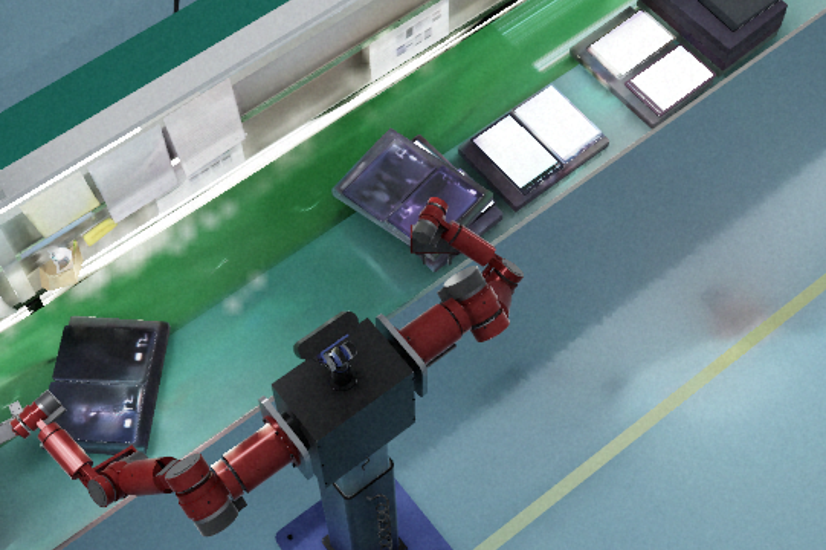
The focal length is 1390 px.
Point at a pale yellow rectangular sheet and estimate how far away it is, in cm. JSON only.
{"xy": [61, 199], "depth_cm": 366.7}
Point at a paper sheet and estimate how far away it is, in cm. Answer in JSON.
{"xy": [200, 141], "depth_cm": 390.1}
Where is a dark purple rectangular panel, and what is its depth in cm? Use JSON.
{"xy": [379, 185], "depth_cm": 411.8}
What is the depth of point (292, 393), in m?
3.245
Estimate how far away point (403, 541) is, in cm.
441.0
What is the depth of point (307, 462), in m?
3.239
